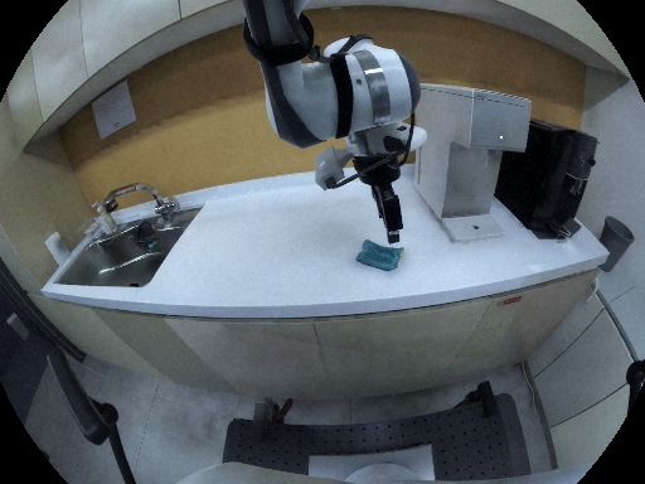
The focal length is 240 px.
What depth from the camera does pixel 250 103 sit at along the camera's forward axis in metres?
0.783

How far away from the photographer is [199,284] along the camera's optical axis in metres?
0.575

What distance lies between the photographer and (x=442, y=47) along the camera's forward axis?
61.3 centimetres

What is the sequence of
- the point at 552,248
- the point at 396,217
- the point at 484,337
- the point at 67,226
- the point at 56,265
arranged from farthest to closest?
the point at 67,226 > the point at 56,265 > the point at 484,337 > the point at 552,248 > the point at 396,217

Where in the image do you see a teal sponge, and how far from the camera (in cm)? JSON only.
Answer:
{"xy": [383, 255], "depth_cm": 55.7}

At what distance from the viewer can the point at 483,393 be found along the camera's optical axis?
35.0 cm

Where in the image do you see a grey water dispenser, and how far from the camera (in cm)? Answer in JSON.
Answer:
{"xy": [470, 158], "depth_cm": 52.4}

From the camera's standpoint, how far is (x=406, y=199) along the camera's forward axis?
2.581 feet

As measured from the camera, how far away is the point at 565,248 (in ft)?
1.568

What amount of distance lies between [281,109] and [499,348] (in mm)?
1068

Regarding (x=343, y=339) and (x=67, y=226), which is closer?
(x=343, y=339)

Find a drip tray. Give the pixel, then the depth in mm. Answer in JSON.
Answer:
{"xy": [486, 226], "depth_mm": 579}

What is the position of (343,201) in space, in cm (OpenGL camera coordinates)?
(7.2, 14.1, -82.6)

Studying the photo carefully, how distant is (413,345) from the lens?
64.2cm

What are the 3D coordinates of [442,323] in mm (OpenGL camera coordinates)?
(323, -218, -570)

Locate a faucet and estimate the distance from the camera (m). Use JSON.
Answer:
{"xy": [108, 207], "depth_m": 0.625}

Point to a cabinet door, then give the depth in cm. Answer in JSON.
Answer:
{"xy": [295, 373], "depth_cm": 77.2}

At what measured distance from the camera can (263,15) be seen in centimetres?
10.5

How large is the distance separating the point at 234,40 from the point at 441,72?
2.538ft

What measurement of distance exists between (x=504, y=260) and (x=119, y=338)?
58.17 inches

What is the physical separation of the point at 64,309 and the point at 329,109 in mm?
1517

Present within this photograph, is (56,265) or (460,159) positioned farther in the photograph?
(56,265)
